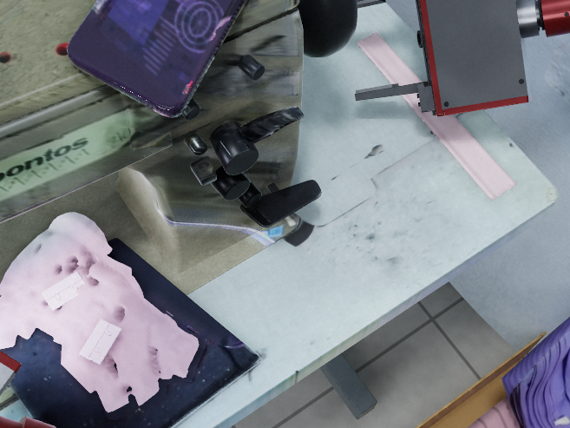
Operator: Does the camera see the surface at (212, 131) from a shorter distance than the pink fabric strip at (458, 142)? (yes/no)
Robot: yes
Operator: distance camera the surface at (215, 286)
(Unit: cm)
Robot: about 71.7 centimetres
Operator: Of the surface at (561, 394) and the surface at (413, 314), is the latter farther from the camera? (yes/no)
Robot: yes
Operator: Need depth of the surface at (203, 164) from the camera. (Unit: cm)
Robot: about 58.2 centimetres
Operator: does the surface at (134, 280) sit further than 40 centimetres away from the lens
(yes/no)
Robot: yes
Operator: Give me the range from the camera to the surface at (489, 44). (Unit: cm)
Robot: about 69.8 centimetres
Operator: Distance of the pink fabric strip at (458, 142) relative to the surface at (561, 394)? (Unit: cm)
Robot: about 50.4 centimetres
